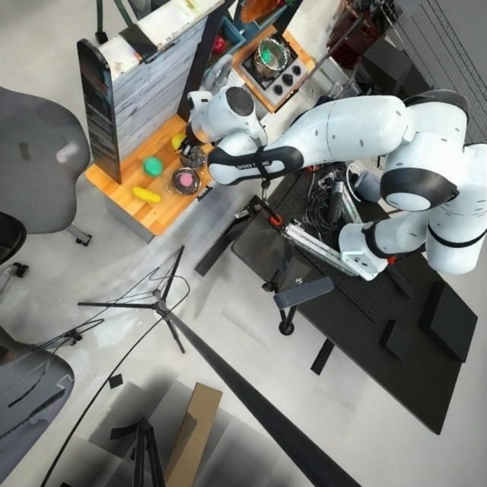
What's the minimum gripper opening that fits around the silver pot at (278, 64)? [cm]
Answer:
About 12.6 cm.
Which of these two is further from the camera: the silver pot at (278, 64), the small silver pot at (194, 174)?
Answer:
The silver pot.
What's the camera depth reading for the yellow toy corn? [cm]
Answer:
About 87.0 cm.
